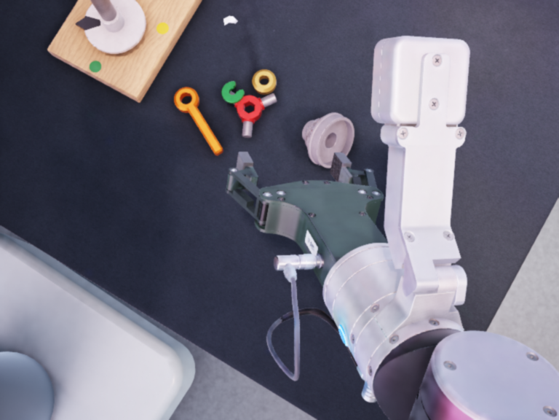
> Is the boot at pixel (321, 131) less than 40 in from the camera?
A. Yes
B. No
A
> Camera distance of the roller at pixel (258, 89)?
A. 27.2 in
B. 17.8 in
A
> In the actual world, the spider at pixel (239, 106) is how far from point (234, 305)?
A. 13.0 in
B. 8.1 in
B
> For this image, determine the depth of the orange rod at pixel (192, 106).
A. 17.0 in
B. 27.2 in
B
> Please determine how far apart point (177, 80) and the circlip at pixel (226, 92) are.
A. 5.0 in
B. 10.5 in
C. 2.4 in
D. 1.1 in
C
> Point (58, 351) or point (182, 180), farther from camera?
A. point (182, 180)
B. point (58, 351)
B
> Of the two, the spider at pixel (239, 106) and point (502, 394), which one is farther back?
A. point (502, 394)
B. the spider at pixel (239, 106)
B
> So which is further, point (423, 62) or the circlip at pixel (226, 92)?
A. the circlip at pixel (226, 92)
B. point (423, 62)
A
